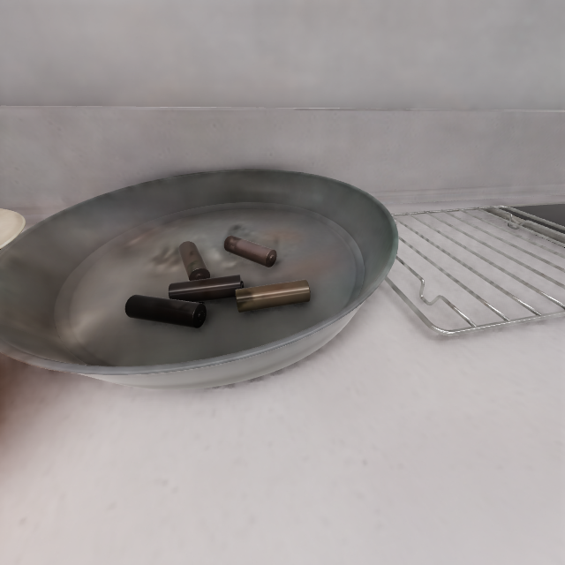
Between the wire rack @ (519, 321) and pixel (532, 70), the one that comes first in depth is the wire rack @ (519, 321).
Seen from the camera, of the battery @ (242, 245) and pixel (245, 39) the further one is pixel (245, 39).
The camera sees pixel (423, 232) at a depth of 24.7 centimeters.
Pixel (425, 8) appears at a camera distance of 22.4 centimeters.
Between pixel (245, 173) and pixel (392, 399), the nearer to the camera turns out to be pixel (392, 399).
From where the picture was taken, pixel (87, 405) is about 10.4 centimeters away.
